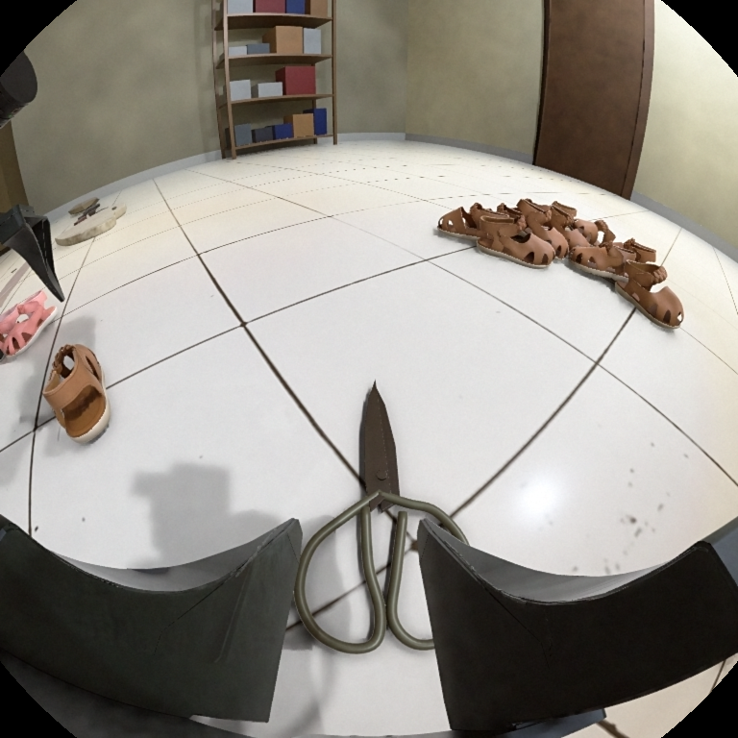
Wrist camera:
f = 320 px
- With respect to the gripper, is the scissors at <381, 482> located on the left or on the right?
- right
- Could you tell me how far to the left or right the point at <168, 360> is from the fingers?
- left: 0.221 m
- left or right to line up w/ the point at <496, 363>?
- right
